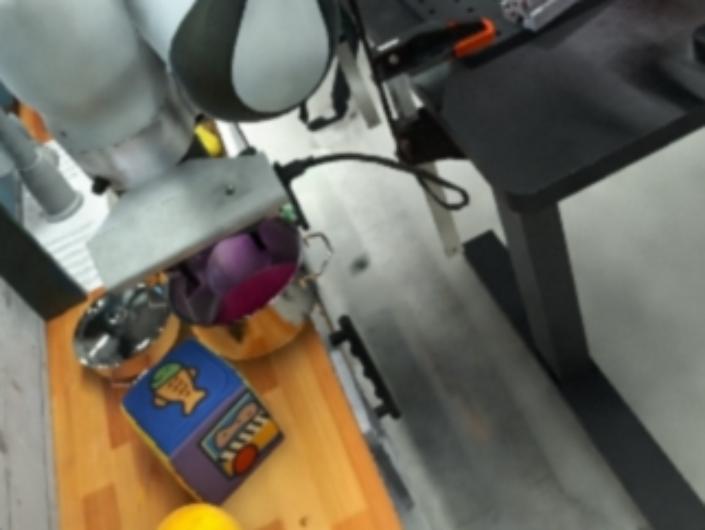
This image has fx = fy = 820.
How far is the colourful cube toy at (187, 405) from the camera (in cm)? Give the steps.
Actual size ≈ 11.1 cm
Edge pixels: (151, 369), (253, 471)
Apparent size = √((253 − 151)² + (471 − 369)²) = 144 px
Depth = focal length × actual size / apparent size = 820 × 11.1 / 144 = 63.2 cm
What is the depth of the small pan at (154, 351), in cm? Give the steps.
Actual size ≈ 6.9 cm
Edge pixels: (109, 377), (177, 333)
Apparent size = √((177 − 109)² + (377 − 333)²) = 81 px
Depth = focal length × actual size / apparent size = 820 × 6.9 / 81 = 69.9 cm
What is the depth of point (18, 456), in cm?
64.4
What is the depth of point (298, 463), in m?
0.62
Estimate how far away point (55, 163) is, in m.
0.95
